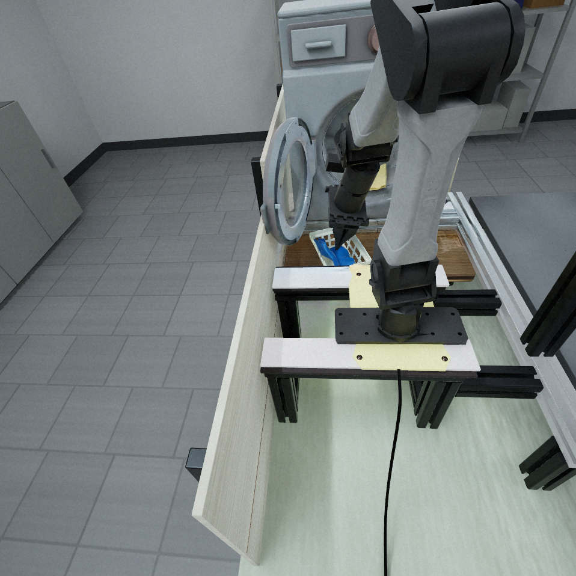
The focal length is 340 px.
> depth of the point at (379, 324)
Roughly 1.8ft
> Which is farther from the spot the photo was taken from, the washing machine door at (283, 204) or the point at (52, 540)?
The point at (52, 540)
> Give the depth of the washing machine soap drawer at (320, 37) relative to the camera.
Roughly 2.1ft
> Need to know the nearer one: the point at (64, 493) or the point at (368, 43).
The point at (368, 43)
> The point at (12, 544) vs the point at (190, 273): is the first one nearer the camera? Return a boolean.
True
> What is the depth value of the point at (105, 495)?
Roughly 4.3ft
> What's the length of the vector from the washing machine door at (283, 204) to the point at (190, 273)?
Roughly 5.5ft
